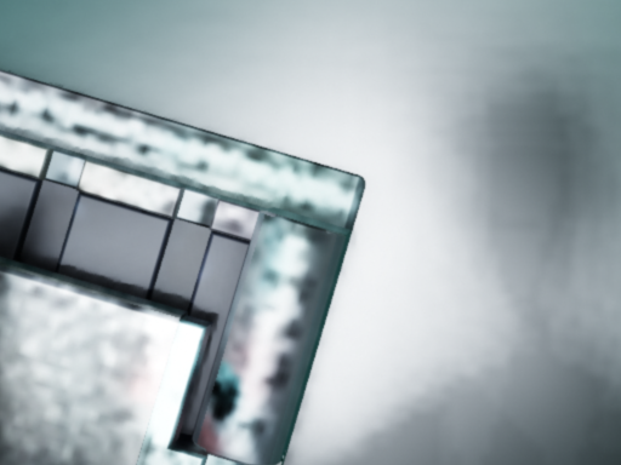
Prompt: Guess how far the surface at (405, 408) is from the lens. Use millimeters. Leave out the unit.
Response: 154

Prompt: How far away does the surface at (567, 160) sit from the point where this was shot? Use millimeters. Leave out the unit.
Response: 152

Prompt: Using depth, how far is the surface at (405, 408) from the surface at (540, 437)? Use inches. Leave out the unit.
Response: 0.6

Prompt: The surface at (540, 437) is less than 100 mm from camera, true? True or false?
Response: false

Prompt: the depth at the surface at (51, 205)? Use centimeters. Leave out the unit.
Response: 14.6

